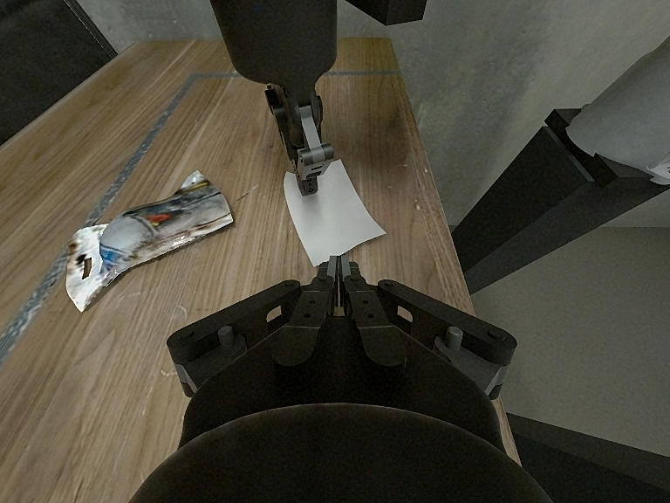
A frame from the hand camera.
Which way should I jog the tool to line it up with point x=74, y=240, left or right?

left

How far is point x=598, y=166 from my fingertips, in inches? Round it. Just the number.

17

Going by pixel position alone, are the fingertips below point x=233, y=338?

no

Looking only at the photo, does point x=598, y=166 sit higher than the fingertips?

yes

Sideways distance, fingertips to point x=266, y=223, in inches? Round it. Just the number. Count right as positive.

-4

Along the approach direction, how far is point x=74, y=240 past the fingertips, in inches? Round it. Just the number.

4

